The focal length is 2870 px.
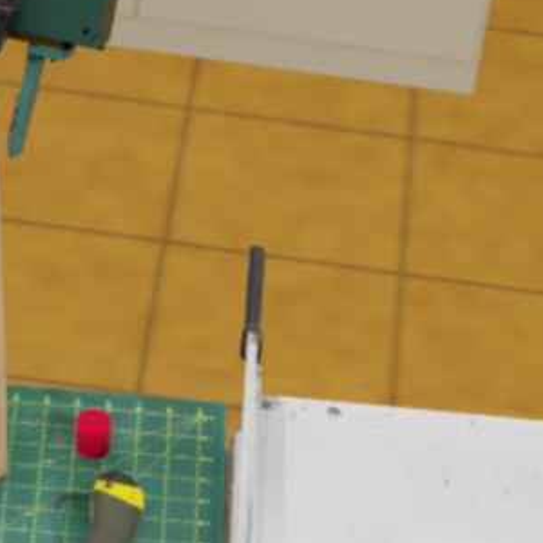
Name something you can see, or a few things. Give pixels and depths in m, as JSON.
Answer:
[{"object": "red glue stick cap", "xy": [98, 442], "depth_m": 2.301}]

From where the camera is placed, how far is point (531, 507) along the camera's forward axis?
226.5 centimetres

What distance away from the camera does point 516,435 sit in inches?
91.82

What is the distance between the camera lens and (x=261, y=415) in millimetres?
2316

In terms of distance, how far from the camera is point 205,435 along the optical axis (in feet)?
7.71

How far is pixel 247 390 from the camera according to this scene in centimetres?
225.9

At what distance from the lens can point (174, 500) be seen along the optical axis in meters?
2.28

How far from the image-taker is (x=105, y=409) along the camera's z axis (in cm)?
236.2

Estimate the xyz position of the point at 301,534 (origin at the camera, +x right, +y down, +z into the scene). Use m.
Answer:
(0.023, 0.203, 2.211)

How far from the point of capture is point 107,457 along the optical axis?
231.6 cm
